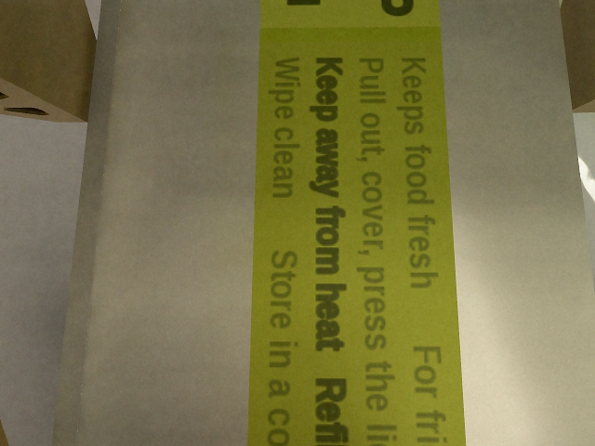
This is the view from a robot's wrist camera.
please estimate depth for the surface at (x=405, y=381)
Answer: Roughly 9.2 cm.
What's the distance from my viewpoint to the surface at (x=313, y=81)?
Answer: Roughly 10.6 cm.
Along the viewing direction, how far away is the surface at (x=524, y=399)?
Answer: Roughly 9.1 cm.
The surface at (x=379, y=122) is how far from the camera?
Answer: Roughly 10.4 cm.
